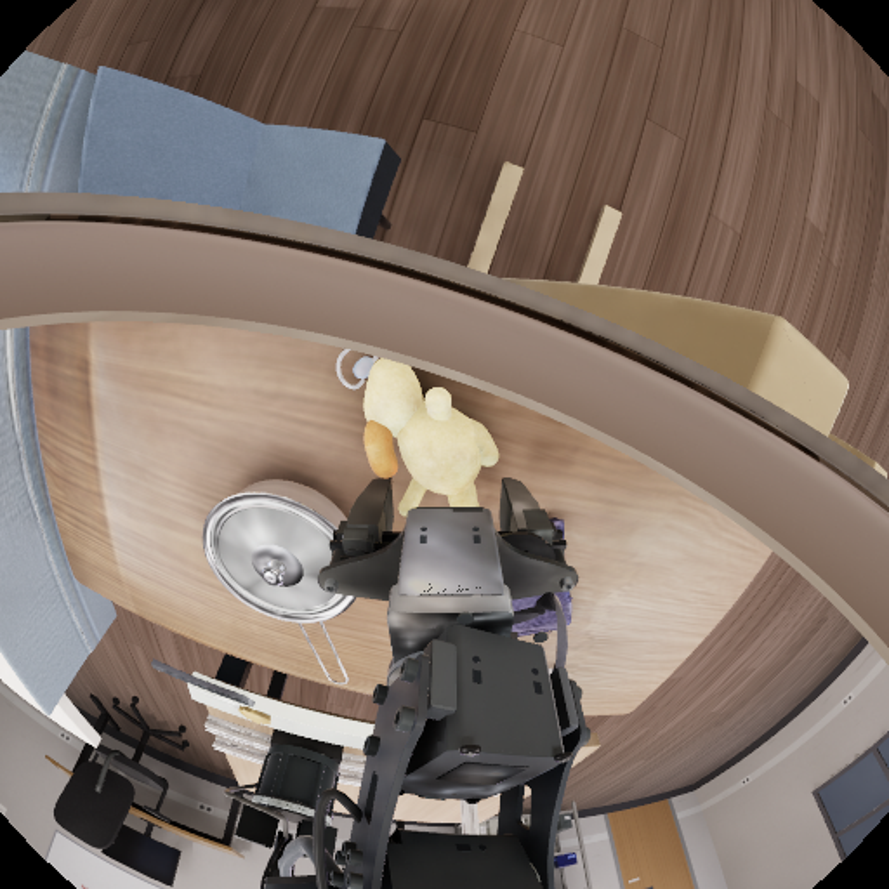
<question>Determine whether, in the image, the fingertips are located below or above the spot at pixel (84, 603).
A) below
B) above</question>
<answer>B</answer>
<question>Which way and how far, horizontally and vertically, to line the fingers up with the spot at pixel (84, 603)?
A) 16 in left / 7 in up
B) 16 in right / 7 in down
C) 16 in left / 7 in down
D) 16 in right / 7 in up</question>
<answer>C</answer>
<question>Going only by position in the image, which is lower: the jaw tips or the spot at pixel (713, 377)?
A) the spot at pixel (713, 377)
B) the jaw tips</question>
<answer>B</answer>
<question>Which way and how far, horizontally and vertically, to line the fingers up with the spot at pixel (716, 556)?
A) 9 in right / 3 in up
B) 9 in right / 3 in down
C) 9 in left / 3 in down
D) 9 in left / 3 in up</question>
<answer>B</answer>
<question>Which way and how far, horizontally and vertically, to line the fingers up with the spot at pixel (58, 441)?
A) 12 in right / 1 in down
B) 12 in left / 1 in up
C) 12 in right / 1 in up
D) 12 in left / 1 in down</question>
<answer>B</answer>
